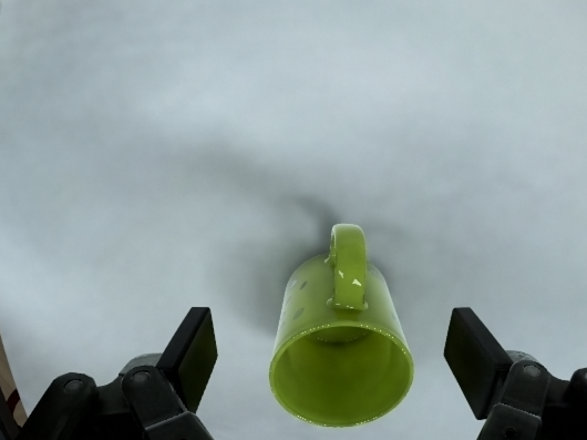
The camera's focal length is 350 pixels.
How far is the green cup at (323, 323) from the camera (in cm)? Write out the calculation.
Real size: about 12.0 cm
Edges: (303, 263), (359, 425)
Size in the image = sqrt((359 - 303)^2 + (425 - 263)^2) = 171 px
Depth = focal length * real size / size in the image = 350 * 12.0 / 171 = 24.6 cm
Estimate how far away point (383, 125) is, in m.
0.225
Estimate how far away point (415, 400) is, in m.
0.336
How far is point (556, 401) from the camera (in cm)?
7.3
